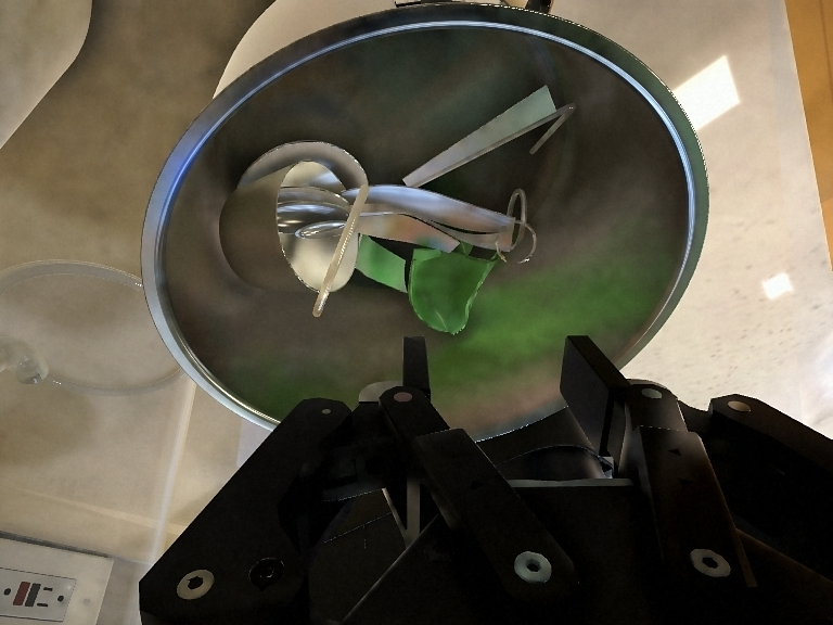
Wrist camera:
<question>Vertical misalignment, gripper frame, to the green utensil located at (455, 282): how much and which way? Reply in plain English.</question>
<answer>Shift 0.4 cm up to line up.</answer>
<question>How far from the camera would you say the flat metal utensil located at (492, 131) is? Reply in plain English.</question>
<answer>The depth is 19.6 cm.</answer>
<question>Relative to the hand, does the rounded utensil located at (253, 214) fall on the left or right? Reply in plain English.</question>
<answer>Hmm, left.</answer>
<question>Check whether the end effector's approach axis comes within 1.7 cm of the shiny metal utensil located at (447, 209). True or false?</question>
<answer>False.</answer>
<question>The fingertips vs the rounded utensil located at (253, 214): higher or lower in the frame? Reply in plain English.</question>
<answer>The fingertips are lower in the frame.</answer>
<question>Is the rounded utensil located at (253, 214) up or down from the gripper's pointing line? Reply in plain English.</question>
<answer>It's up in the gripper's frame.</answer>
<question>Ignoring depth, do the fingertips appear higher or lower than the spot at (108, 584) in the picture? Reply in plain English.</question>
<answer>In the picture, the fingertips appear higher than the spot at (108, 584).</answer>
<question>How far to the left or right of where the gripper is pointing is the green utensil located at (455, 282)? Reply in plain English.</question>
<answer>My estimate is 0.5 cm to the left.</answer>
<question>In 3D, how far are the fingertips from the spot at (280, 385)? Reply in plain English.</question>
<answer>Around 8.9 cm to the spot at (280, 385).</answer>
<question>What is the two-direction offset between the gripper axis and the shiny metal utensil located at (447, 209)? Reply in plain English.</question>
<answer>Move 1.0 cm to the left and 4.0 cm up.</answer>
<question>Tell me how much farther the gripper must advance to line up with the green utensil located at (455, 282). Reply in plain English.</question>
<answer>Looks like 7.6 cm.</answer>
